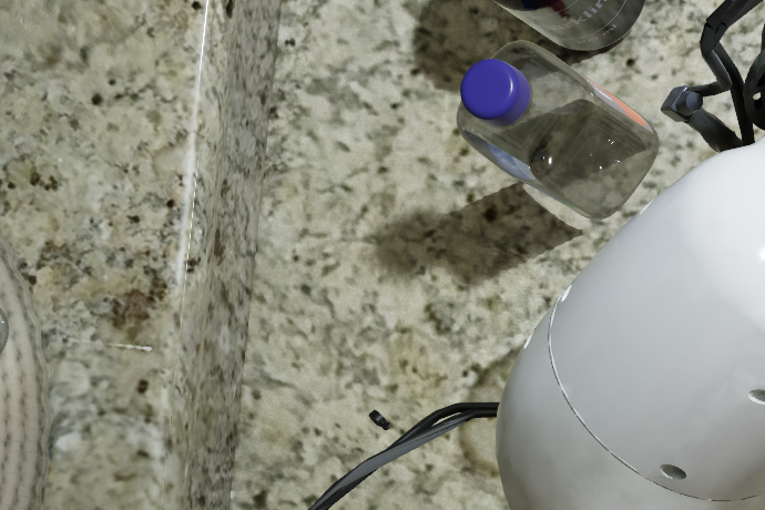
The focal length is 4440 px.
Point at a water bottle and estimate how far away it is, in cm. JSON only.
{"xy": [588, 176], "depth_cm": 226.2}
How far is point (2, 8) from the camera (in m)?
2.346
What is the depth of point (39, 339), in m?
2.296
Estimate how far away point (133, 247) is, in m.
2.292
